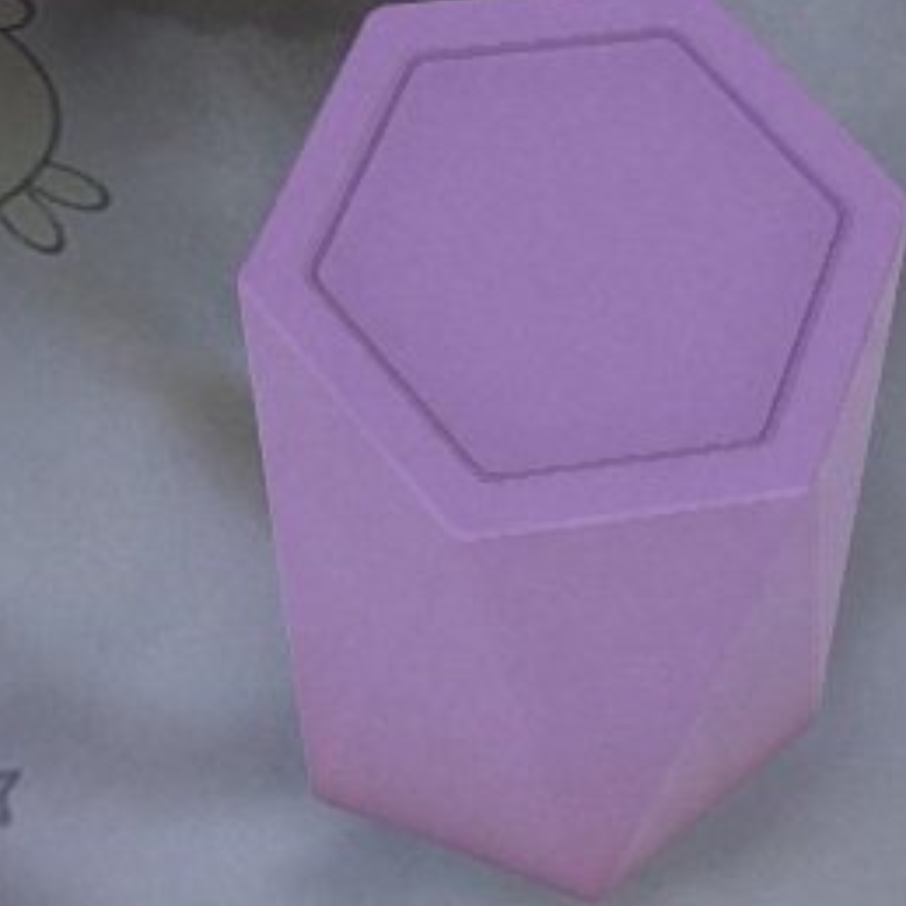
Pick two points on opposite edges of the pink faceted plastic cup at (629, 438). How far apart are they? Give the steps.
Physical size ≈ 5.2 cm
Endpoints: (249, 368), (860, 482)
Apparent size = √((860 − 249)² + (482 − 368)²) = 622 px
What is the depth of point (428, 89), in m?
0.159
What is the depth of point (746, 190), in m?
0.158
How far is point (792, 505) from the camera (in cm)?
14.9
